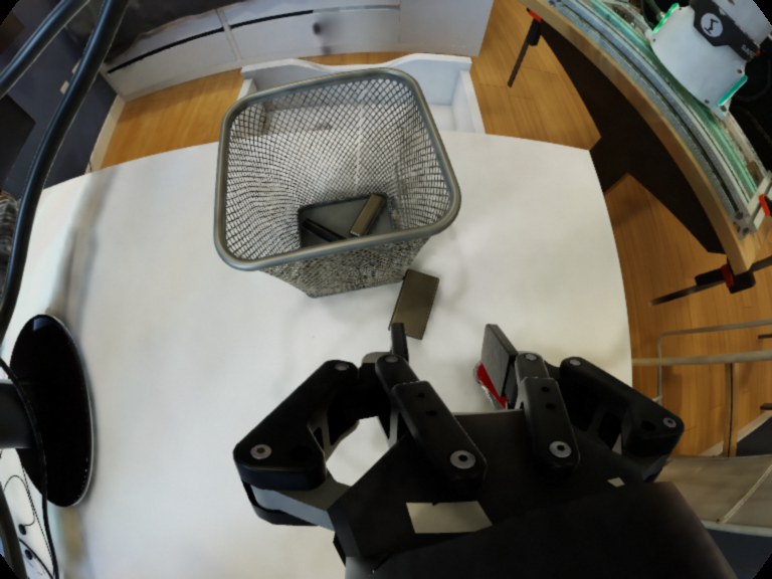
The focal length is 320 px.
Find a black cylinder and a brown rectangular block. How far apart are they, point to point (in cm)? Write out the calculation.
Black cylinder: pixel (311, 227), depth ≈ 22.1 cm
Brown rectangular block: pixel (414, 314), depth ≈ 21.3 cm
Offset across the image ≈ 9.4 cm
Depth offset = 22.1 - 21.3 = 0.8 cm
Total distance = sqrt(offset across the image^2 + depth offset^2) = sqrt(9.4^2 + 0.8^2) = 9.4 cm
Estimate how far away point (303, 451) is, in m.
0.074
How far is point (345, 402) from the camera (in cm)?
10.9
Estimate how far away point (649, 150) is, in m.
0.365
